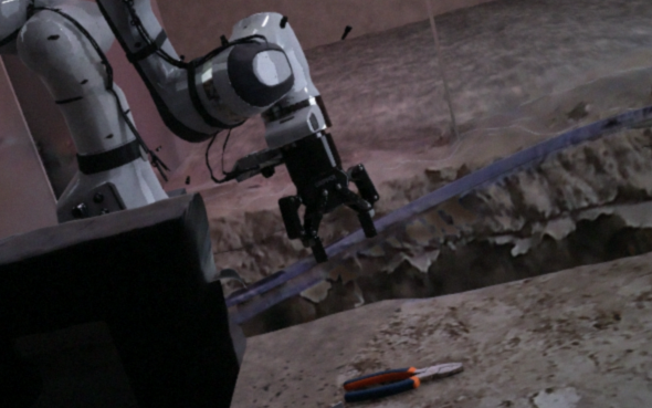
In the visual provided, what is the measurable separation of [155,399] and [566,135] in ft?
6.190

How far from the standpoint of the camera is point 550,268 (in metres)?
2.275

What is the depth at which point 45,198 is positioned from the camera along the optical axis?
8.271ft

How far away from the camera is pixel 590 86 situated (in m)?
2.446

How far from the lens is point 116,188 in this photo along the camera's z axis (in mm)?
1429

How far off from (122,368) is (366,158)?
1.881 m

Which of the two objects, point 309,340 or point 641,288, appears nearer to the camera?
point 641,288

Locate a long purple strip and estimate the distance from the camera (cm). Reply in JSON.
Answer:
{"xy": [391, 216], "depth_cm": 216.2}

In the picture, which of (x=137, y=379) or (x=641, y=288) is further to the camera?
(x=641, y=288)

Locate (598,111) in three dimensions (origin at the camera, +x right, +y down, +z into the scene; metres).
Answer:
(0.765, -0.261, 2.323)

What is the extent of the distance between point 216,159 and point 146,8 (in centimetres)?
198.9

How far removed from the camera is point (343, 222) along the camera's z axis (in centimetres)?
229.3

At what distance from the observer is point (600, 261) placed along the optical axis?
228.2 centimetres

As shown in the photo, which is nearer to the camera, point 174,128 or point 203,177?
point 174,128

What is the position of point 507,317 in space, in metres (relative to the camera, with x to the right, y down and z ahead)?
(0.317, 0.198, 1.442)

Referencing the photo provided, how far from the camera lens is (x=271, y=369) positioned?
1.488 m

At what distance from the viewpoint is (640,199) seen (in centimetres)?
220.8

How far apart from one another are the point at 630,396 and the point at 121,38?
84.4cm
